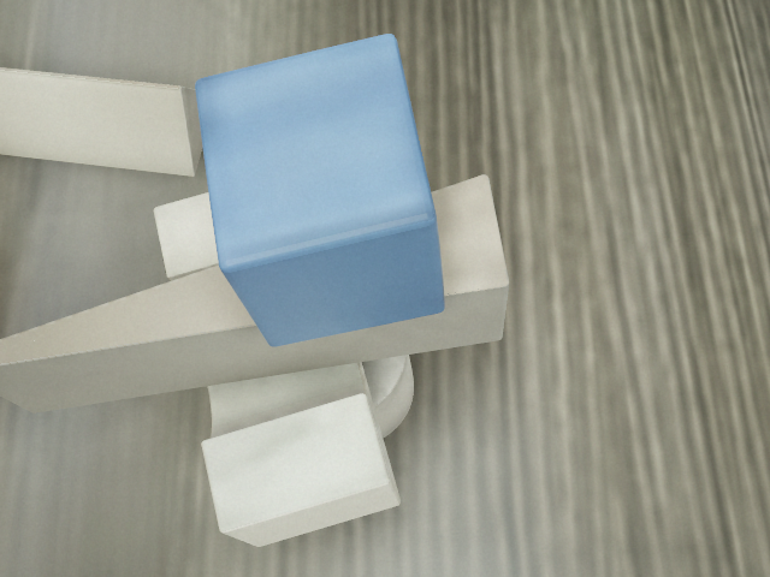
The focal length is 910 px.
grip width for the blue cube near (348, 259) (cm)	2.8
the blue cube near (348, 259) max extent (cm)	4.1
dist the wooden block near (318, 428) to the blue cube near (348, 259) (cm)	4.5
